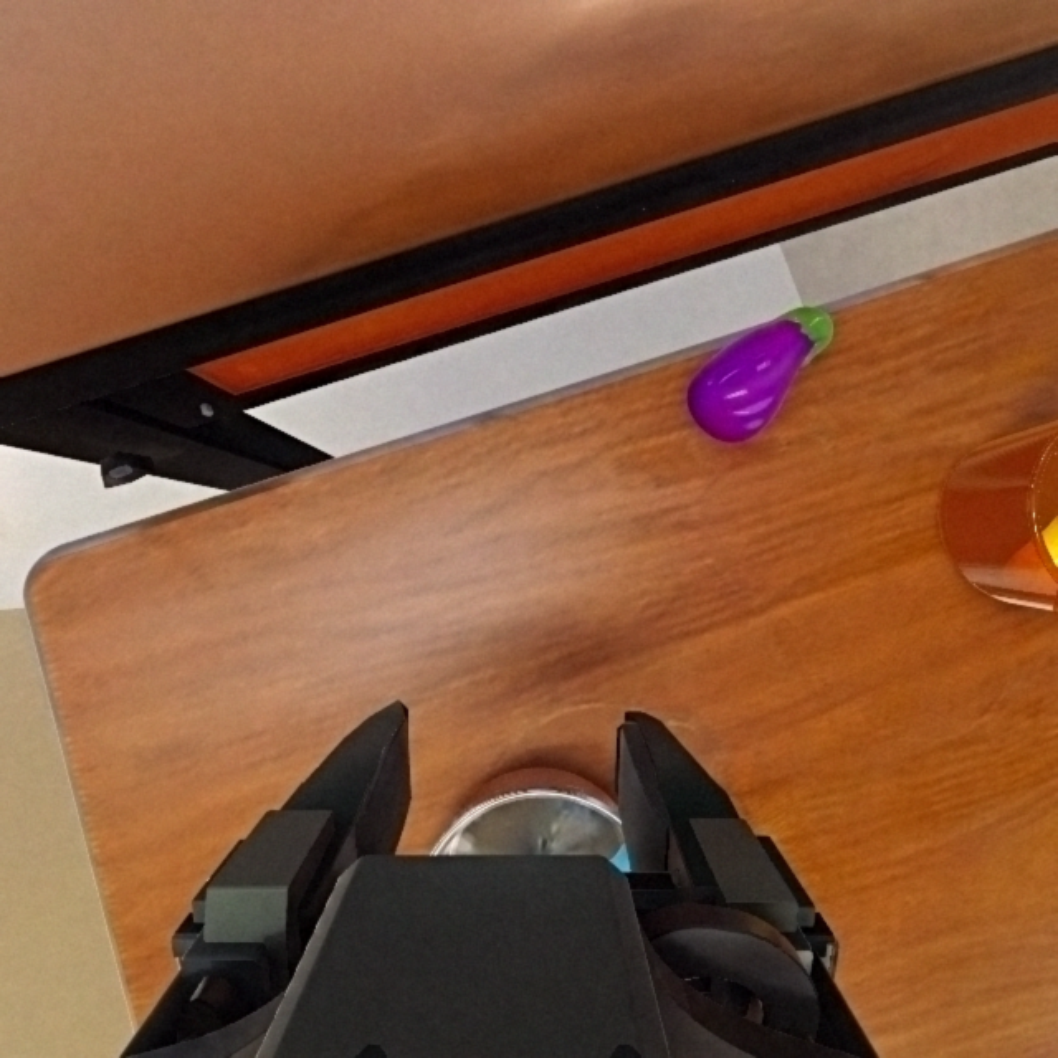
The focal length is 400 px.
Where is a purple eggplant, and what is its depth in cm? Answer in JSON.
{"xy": [751, 369], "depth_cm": 16.8}
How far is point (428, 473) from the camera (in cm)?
18.6
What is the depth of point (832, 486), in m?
0.189
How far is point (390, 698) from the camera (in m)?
0.180
